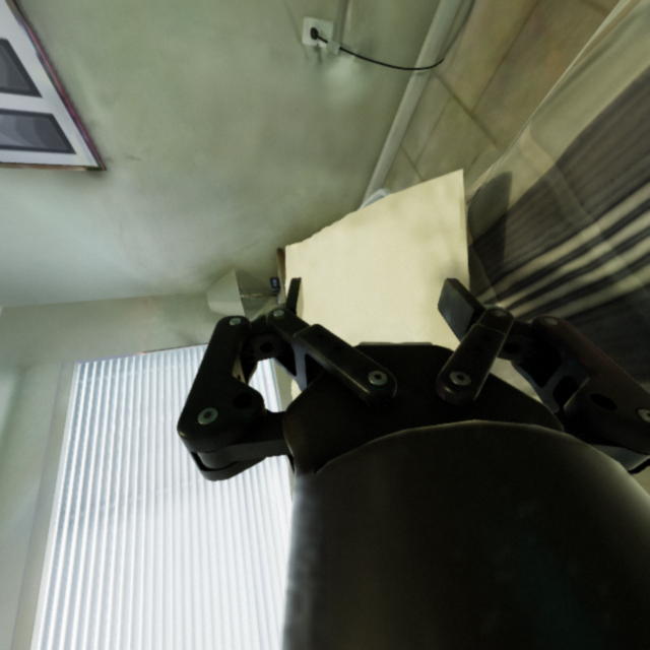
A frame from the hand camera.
Tell me the distance from the camera to pixel (362, 179). Answer in feet.

5.0

Tell me the distance from the camera to pixel (213, 119). Answer in feet.

3.6

Tell me the distance from the camera to pixel (265, 232). Answer in feet.

5.6

Tell me the distance from the camera to pixel (231, 193). Answer in feet.

4.6

Tell me the distance from the camera to pixel (383, 253). Answer in feet.

0.9

Tell me the distance from the camera to pixel (609, 134). Answer in feet.

0.5

